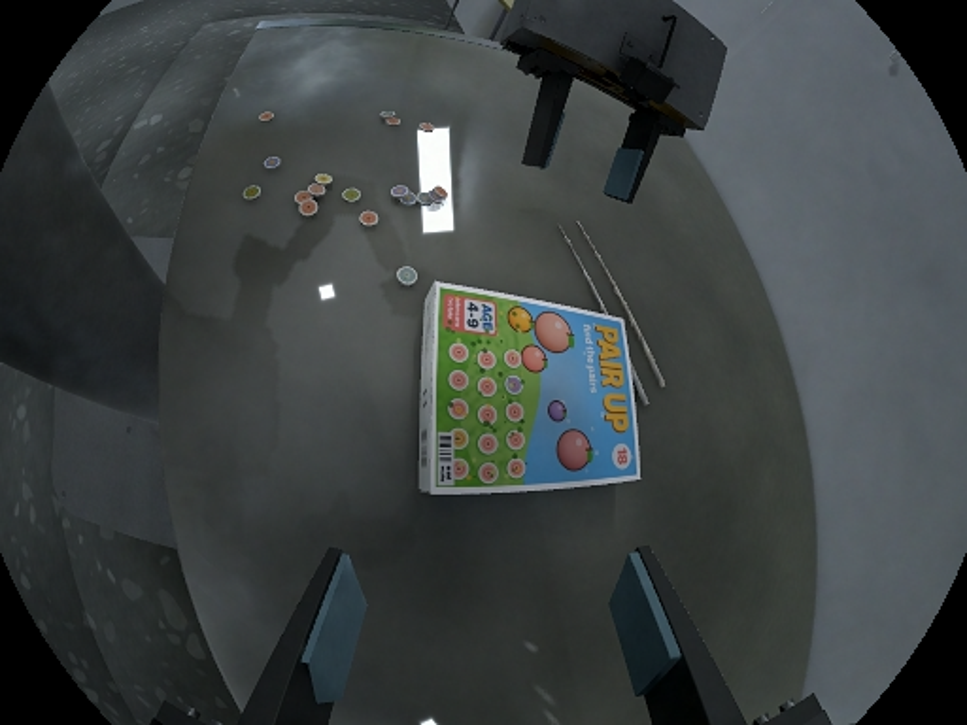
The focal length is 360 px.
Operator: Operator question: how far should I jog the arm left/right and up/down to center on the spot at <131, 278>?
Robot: left by 28.6 centimetres, up by 10.3 centimetres
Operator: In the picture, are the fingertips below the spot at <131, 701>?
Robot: no
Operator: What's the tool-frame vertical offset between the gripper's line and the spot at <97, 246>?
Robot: up by 13.0 centimetres
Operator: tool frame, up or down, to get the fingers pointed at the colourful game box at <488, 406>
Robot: down
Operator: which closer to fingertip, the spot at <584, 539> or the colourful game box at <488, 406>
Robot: the colourful game box
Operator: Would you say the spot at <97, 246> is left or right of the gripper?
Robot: left
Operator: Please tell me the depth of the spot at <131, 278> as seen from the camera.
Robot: 18.2 centimetres
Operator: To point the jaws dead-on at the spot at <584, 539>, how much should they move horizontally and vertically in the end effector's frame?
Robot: right by 8.8 centimetres, down by 14.1 centimetres
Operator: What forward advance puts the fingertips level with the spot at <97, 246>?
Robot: 8.0 centimetres
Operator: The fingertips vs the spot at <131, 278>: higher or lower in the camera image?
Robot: lower
